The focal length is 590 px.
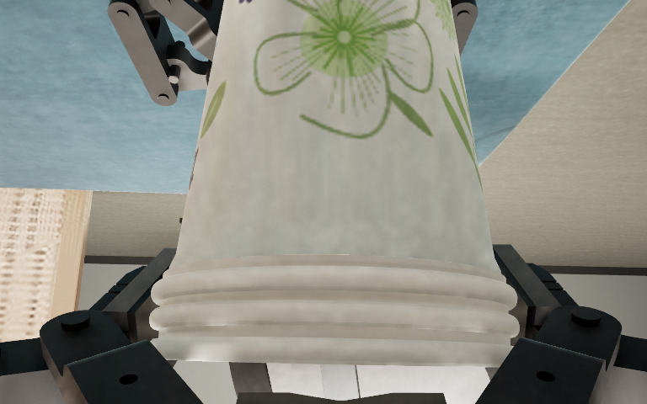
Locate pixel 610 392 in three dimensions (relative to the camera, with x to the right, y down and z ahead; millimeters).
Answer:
(50, 33, 103)

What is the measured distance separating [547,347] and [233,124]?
0.064 metres

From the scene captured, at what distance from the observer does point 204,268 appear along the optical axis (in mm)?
98

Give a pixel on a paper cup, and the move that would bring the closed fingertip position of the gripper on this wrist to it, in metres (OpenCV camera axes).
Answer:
[327,139], offset (-0.003, -0.030, -0.055)

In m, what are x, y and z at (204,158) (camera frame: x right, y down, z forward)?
(-0.023, -0.008, 0.113)

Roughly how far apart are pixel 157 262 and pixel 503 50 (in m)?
0.349

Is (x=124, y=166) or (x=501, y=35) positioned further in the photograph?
(x=124, y=166)

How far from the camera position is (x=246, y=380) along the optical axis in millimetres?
334

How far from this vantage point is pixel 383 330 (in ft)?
0.292

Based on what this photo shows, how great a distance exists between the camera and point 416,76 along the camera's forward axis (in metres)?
0.109

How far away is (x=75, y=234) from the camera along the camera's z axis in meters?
0.823

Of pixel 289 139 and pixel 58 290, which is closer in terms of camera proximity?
pixel 289 139

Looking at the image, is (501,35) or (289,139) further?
(501,35)

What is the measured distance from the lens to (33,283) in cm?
80.1

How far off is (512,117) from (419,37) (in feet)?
1.474

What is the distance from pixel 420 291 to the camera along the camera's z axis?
91 mm

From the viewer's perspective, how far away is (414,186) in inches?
3.92

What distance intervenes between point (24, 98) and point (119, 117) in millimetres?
80
